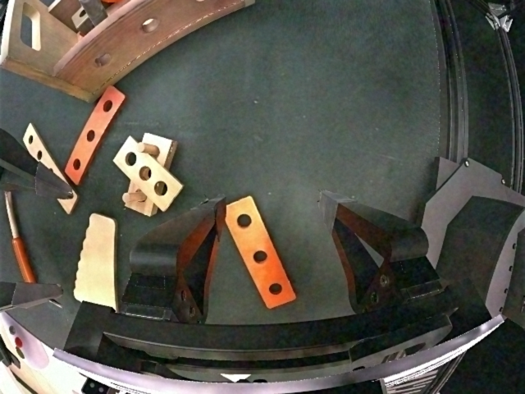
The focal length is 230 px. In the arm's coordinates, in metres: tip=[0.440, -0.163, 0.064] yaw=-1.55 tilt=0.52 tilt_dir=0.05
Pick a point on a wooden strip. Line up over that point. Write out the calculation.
Wooden strip: at (162, 159)
Where the gripper would land: (268, 188)
Offset right in the image ≈ -0.089 m
Offset up in the image ≈ 0.030 m
Image right, in the arm's axes = (cos(yaw), sin(yaw)) = (cos(-1.55), sin(-1.55)) = (0.021, -1.000)
Image up, in the arm's axes = (-sin(yaw), cos(yaw)) = (1.000, 0.021)
Move = offset right × image right + offset up × image up = -0.089 × (0.021, -1.000) + 0.030 × (1.000, 0.021) = (0.028, 0.090) m
Target = tip + move = (0.440, -0.163) + (0.028, 0.090) = (0.468, -0.073) m
Length of the move = √(0.028² + 0.090²) = 0.094 m
Already lined up (within 0.02 m)? 0.094 ≥ 0.02, so no
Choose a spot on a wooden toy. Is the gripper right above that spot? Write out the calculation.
Wooden toy: at (149, 148)
Where the gripper would land: (268, 188)
Offset right in the image ≈ -0.095 m
Offset up in the image ≈ 0.039 m
Image right, in the arm's axes = (cos(yaw), sin(yaw)) = (cos(-1.55), sin(-1.55)) = (0.021, -1.000)
Image up, in the arm's axes = (-sin(yaw), cos(yaw)) = (1.000, 0.021)
Move = offset right × image right + offset up × image up = -0.095 × (0.021, -1.000) + 0.039 × (1.000, 0.021) = (0.037, 0.096) m
Target = tip + move = (0.440, -0.163) + (0.037, 0.096) = (0.477, -0.067) m
Length of the move = √(0.037² + 0.096²) = 0.103 m
Lined up (within 0.02 m)? 0.103 ≥ 0.02, so no
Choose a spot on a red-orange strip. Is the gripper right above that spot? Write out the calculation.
Red-orange strip: at (106, 119)
Where the gripper would land: (268, 188)
Offset right in the image ≈ -0.161 m
Offset up in the image ≈ 0.078 m
Image right, in the arm's axes = (cos(yaw), sin(yaw)) = (cos(-1.55), sin(-1.55)) = (0.021, -1.000)
Image up, in the arm's axes = (-sin(yaw), cos(yaw)) = (1.000, 0.021)
Move = offset right × image right + offset up × image up = -0.161 × (0.021, -1.000) + 0.078 × (1.000, 0.021) = (0.075, 0.163) m
Target = tip + move = (0.440, -0.163) + (0.075, 0.163) = (0.515, 0.000) m
Length of the move = √(0.075² + 0.163²) = 0.179 m
Lined up (within 0.02 m)? 0.179 ≥ 0.02, so no
